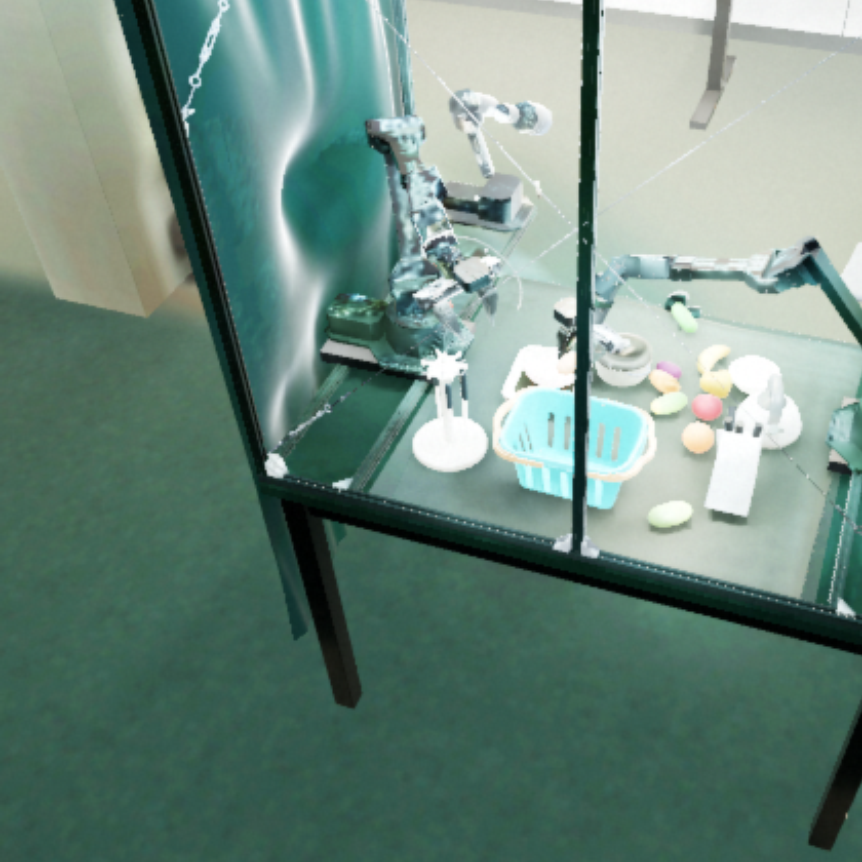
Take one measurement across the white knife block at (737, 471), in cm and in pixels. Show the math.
Real span ≈ 7.1 cm
Edges: (714, 466), (755, 476)
Span in pixels = √((755 − 714)² + (476 − 466)²) = 42 px
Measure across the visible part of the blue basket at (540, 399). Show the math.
Real span ≈ 18.7 cm
Edges: (531, 488), (535, 386)
Span in pixels = √((535 − 531)² + (488 − 386)²) = 102 px
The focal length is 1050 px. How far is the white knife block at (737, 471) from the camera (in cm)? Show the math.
Distance = focal length × real span ÷ span in pixels = 1050 × 7.1 ÷ 42 = 177.5 cm
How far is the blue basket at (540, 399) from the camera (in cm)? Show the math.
Distance = focal length × real span ÷ span in pixels = 1050 × 18.7 ÷ 102 = 192.5 cm
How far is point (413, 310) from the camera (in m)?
2.082
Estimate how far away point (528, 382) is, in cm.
207.9
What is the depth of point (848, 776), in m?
2.027
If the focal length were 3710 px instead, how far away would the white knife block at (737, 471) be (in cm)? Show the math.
Distance = focal length × real span ÷ span in pixels = 3710 × 7.1 ÷ 42 = 627.2 cm
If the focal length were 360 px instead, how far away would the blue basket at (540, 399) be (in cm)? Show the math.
Distance = focal length × real span ÷ span in pixels = 360 × 18.7 ÷ 102 = 66.0 cm
